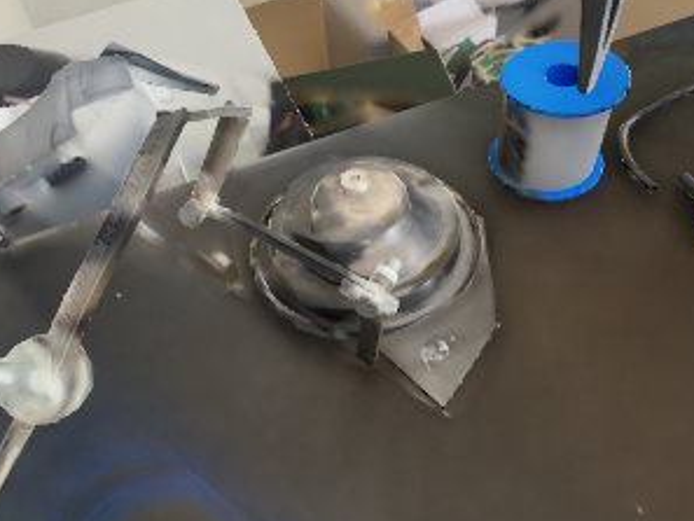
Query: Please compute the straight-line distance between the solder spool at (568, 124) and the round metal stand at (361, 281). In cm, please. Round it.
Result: 14 centimetres
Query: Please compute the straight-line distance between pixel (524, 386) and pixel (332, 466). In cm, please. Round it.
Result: 8 centimetres
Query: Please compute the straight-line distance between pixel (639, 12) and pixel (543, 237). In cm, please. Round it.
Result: 166 centimetres
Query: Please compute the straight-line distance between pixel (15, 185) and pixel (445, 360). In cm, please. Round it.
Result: 40 centimetres
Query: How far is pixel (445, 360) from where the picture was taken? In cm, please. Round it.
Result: 28 centimetres
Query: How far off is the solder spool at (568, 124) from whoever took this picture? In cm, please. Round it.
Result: 30 centimetres
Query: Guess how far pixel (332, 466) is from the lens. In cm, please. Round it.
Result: 26 centimetres
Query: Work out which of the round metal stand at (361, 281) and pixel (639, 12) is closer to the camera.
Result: the round metal stand at (361, 281)
